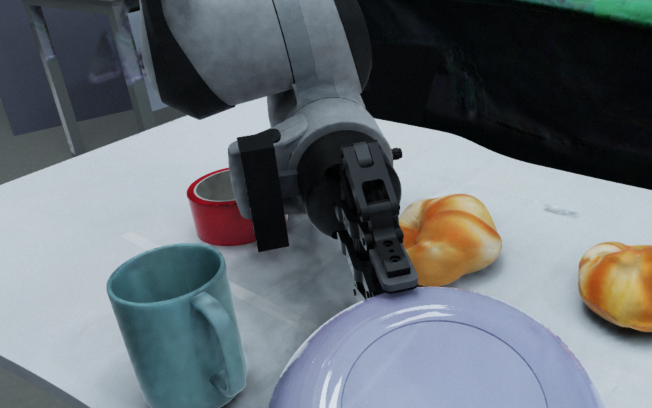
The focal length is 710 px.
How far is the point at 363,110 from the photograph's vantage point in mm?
589

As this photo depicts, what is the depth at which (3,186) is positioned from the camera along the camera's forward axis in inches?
36.51

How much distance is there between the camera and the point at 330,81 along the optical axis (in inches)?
23.49

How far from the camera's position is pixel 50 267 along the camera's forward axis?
712mm

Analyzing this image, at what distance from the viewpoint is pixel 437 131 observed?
0.910 meters

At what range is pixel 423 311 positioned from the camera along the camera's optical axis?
1.352 ft

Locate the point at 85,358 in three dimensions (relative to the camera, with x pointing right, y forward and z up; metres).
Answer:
(-0.189, 0.565, -0.121)

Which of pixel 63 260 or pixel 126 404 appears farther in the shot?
pixel 63 260

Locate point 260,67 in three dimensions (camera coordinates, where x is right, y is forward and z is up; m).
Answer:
(-0.051, 0.570, 0.108)

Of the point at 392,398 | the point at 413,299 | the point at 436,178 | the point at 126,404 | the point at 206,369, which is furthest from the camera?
the point at 436,178

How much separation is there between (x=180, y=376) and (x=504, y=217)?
362mm

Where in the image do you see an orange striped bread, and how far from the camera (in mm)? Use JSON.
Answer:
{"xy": [642, 296], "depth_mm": 478}

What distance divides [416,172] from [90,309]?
1.238 ft

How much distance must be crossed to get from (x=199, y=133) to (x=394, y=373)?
2.289 ft

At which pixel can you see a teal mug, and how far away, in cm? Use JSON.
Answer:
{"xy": [188, 370], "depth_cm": 45.8}

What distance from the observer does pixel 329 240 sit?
68.7cm

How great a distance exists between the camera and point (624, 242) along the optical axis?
61.2cm

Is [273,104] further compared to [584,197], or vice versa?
[584,197]

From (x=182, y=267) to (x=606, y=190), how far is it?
1.435 ft
